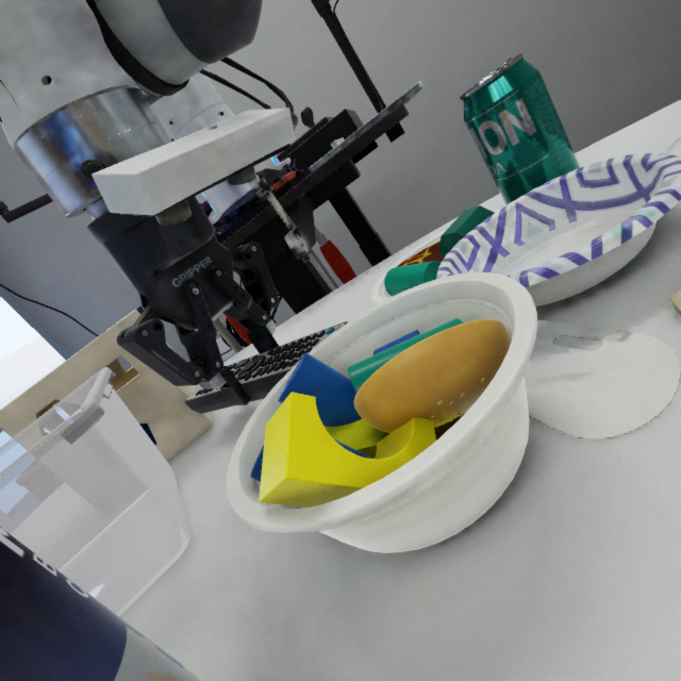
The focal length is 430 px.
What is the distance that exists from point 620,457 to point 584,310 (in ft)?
0.348

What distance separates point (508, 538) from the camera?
15.8 cm

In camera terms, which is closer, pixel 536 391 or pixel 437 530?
pixel 437 530

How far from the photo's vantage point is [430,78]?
1766 millimetres

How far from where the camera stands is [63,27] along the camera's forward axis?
0.790 ft

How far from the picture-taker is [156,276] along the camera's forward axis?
11.81 inches

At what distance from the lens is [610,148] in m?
0.416

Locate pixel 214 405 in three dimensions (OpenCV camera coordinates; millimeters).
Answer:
(-115, 60, 393)

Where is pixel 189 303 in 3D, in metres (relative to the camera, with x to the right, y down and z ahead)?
(-0.110, -0.027, 0.314)

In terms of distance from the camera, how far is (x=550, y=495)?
0.530 feet

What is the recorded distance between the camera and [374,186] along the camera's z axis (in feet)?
6.497

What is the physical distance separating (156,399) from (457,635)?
0.370 m

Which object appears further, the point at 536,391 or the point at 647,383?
the point at 536,391

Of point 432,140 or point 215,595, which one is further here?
point 432,140

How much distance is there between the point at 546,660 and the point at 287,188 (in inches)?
24.35

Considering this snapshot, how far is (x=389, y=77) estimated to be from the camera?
1779mm

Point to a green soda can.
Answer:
[525,129]

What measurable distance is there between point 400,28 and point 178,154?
6.213ft
